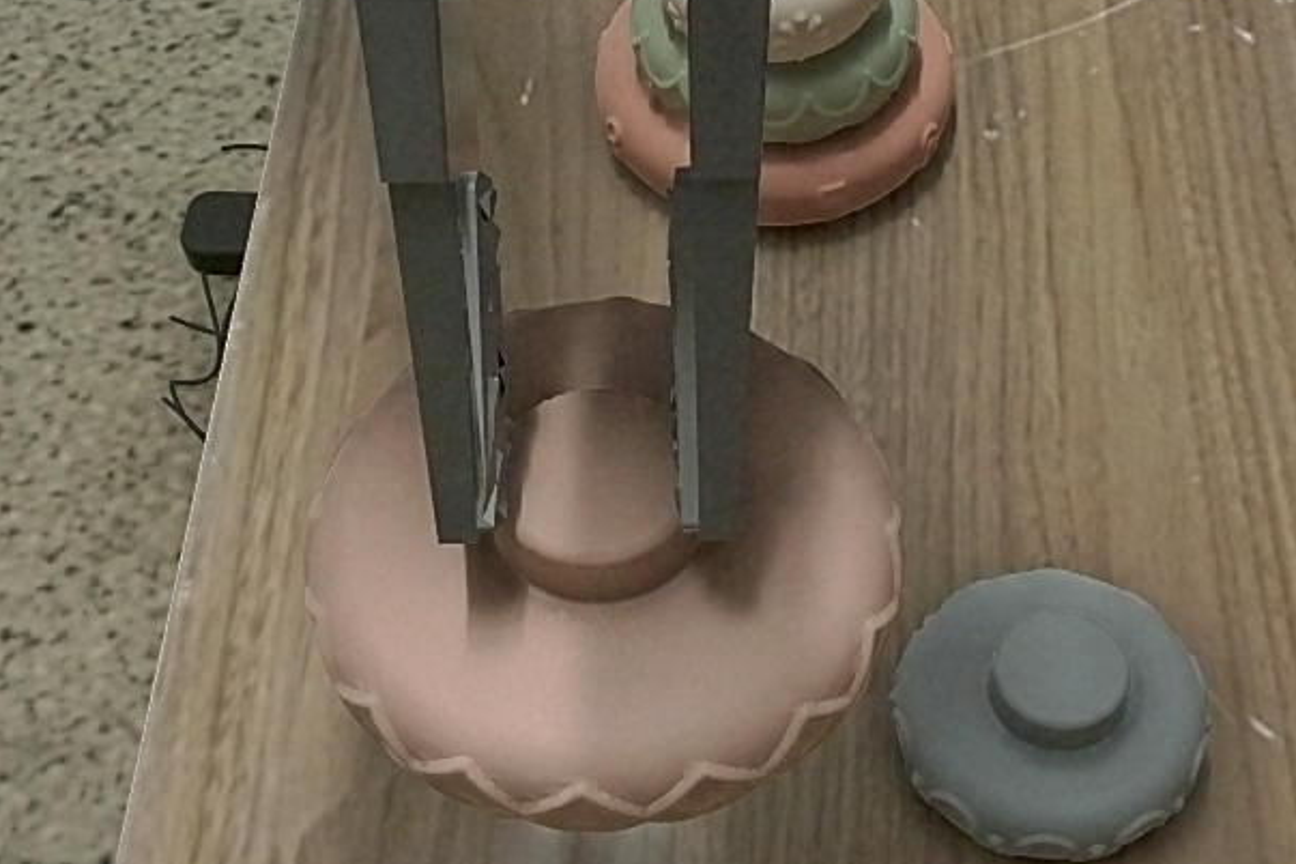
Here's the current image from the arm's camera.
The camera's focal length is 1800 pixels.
(1) Hey, how wide's the blue gray ring at <1075, 744>? Tell me briefly.
Solution: Edge to edge, the blue gray ring at <1075, 744> spans 6.0 cm.
